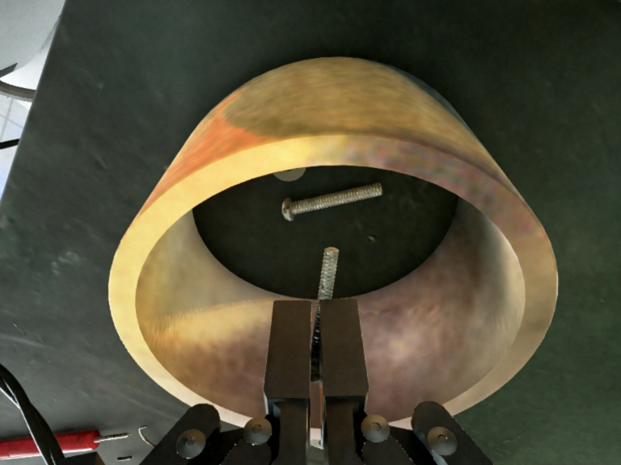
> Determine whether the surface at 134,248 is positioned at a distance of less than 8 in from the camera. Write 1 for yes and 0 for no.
1
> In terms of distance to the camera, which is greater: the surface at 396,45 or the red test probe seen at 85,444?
The red test probe seen at 85,444.
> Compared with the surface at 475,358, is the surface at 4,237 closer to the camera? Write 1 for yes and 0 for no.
0
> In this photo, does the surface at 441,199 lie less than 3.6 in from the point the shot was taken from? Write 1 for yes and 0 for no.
0
